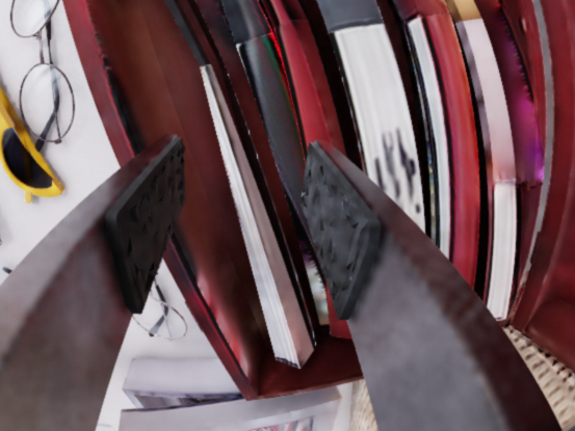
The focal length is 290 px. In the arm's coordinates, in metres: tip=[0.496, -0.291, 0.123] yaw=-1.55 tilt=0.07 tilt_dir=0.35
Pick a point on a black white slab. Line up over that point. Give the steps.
Black white slab: pixel (355, 50)
Where the gripper would land: (248, 138)
Error right in the image ≈ 0.043 m
Error up in the image ≈ 0.048 m
Image right, in the arm's axes = (cos(yaw), sin(yaw)) = (cos(-1.55), sin(-1.55)) = (0.021, -1.000)
Image up, in the arm's axes = (-sin(yaw), cos(yaw)) = (1.000, 0.021)
Move = error right × image right + error up × image up = 0.043 × (0.021, -1.000) + 0.048 × (1.000, 0.021) = (0.049, -0.042) m
New position = tip + move = (0.496, -0.291) + (0.049, -0.042) = (0.545, -0.333) m
Length of the move = √(0.049² + (-0.042)²) = 0.065 m
Lined up to begin with (within 0.02 m)? 0.065 ≥ 0.02, so no
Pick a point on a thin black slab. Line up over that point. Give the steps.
Thin black slab: pixel (252, 27)
Where the gripper would land: (248, 138)
Error right in the image ≈ -0.001 m
Error up in the image ≈ 0.057 m
Image right, in the arm's axes = (cos(yaw), sin(yaw)) = (cos(-1.55), sin(-1.55)) = (0.021, -1.000)
Image up, in the arm's axes = (-sin(yaw), cos(yaw)) = (1.000, 0.021)
Move = error right × image right + error up × image up = -0.001 × (0.021, -1.000) + 0.057 × (1.000, 0.021) = (0.057, 0.002) m
New position = tip + move = (0.496, -0.291) + (0.057, 0.002) = (0.553, -0.289) m
Length of the move = √(0.057² + 0.002²) = 0.057 m
Lined up to begin with (within 0.02 m)? 0.057 ≥ 0.02, so no
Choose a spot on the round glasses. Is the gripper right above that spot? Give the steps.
Round glasses: pixel (31, 1)
Where the gripper would land: (248, 138)
Error right in the image ≈ -0.139 m
Error up in the image ≈ 0.100 m
Image right, in the arm's axes = (cos(yaw), sin(yaw)) = (cos(-1.55), sin(-1.55)) = (0.021, -1.000)
Image up, in the arm's axes = (-sin(yaw), cos(yaw)) = (1.000, 0.021)
Move = error right × image right + error up × image up = -0.139 × (0.021, -1.000) + 0.100 × (1.000, 0.021) = (0.097, 0.141) m
New position = tip + move = (0.496, -0.291) + (0.097, 0.141) = (0.593, -0.150) m
Length of the move = √(0.097² + 0.141²) = 0.171 m
Lined up (within 0.02 m)? 0.171 ≥ 0.02, so no
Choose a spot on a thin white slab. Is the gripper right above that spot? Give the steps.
Thin white slab: pixel (283, 303)
Where the gripper would land: (248, 138)
Error right in the image ≈ 0.025 m
Error up in the image ≈ -0.091 m
Image right, in the arm's axes = (cos(yaw), sin(yaw)) = (cos(-1.55), sin(-1.55)) = (0.021, -1.000)
Image up, in the arm's axes = (-sin(yaw), cos(yaw)) = (1.000, 0.021)
Move = error right × image right + error up × image up = 0.025 × (0.021, -1.000) + (-0.091) × (1.000, 0.021) = (-0.090, -0.027) m
New position = tip + move = (0.496, -0.291) + (-0.090, -0.027) = (0.406, -0.318) m
Length of the move = √((-0.090)² + (-0.027)²) = 0.094 m
Lined up (within 0.02 m)? 0.094 ≥ 0.02, so no
